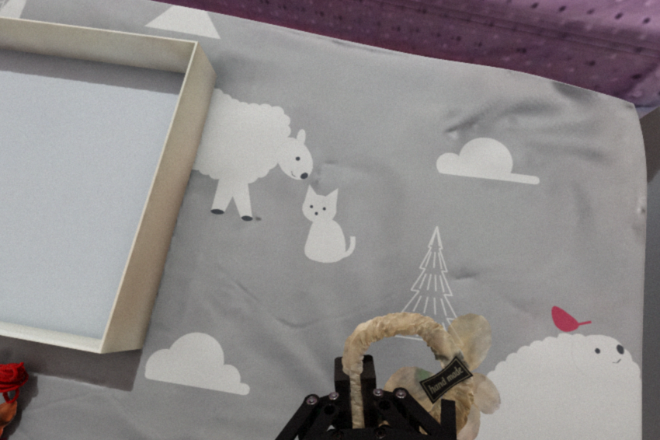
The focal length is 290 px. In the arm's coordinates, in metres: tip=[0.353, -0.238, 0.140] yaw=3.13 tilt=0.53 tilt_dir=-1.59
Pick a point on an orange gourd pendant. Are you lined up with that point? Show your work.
Orange gourd pendant: at (12, 374)
Spot straight below the gripper: (352, 355)
Error right in the picture ≈ -0.234 m
Error up in the picture ≈ 0.007 m (as if seen from straight overhead; perspective puts the point's pixel below the landing spot)
Picture right, in the arm's axes = (cos(yaw), sin(yaw)) = (cos(3.13), sin(3.13)) = (-1.000, 0.012)
Picture up, in the arm's axes = (-sin(yaw), cos(yaw)) = (-0.012, -1.000)
Move = error right × picture right + error up × picture up = -0.234 × (-1.000, 0.012) + 0.007 × (-0.012, -1.000) = (0.234, -0.010) m
Goal = tip + move = (0.353, -0.238) + (0.234, -0.010) = (0.587, -0.248) m
Length of the move = √(0.234² + (-0.010)²) = 0.234 m
Lined up (within 0.02 m)? 0.234 ≥ 0.02, so no
